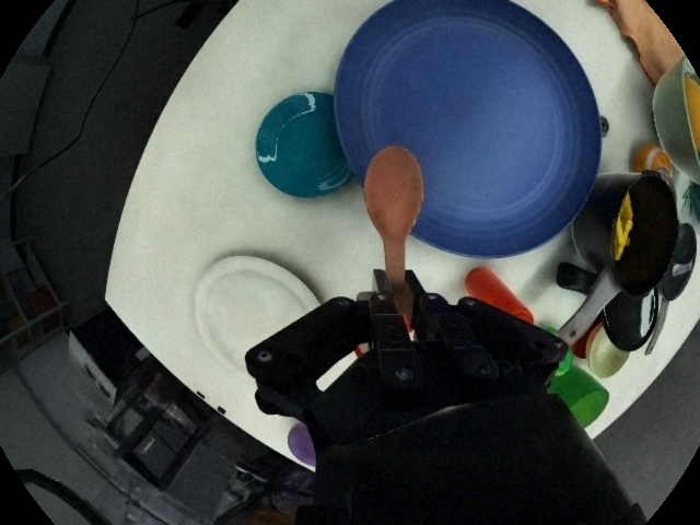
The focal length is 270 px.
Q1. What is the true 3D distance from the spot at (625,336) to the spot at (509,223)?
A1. around 0.217 m

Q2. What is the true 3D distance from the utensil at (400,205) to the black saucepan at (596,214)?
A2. around 0.187 m

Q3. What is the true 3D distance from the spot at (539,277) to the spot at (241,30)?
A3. around 0.420 m

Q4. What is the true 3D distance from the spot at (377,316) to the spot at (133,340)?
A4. around 1.669 m

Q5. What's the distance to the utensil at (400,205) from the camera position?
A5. around 0.157 m

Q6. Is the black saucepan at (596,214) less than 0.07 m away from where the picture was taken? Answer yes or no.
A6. no

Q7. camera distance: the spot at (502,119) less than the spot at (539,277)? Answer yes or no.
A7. yes

